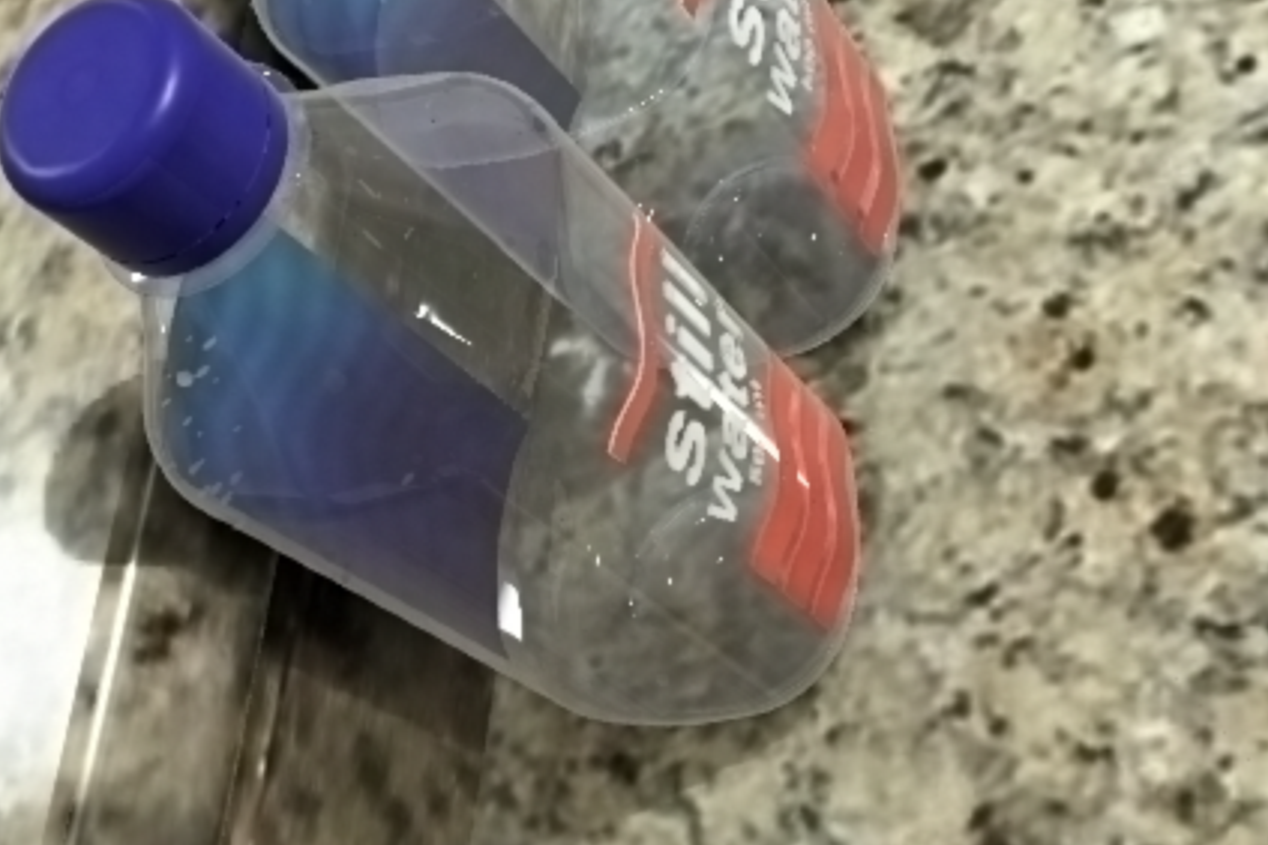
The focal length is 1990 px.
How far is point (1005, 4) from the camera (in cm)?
39.6
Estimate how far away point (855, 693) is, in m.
0.360
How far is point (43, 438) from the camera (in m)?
0.306
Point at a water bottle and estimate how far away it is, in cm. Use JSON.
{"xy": [544, 403], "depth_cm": 25.9}
